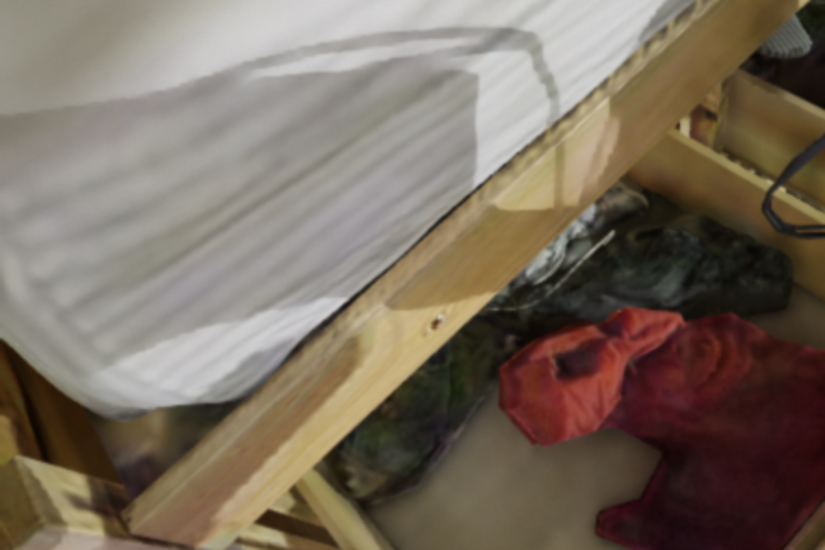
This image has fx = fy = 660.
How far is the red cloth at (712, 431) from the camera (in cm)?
67.7
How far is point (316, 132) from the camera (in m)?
0.362
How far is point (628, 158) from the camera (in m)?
0.599
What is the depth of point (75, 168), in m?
0.314
